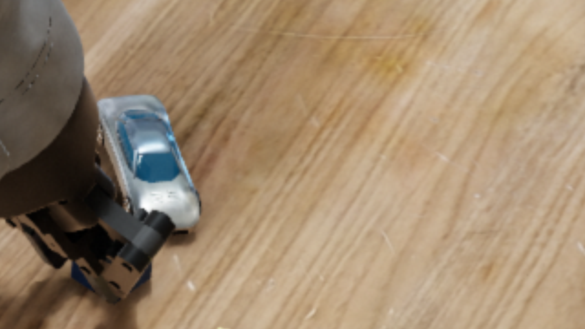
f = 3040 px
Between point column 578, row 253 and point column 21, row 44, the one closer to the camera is point column 21, row 44.
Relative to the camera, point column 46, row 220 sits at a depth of 1.21 m.
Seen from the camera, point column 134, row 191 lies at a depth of 1.35 m.
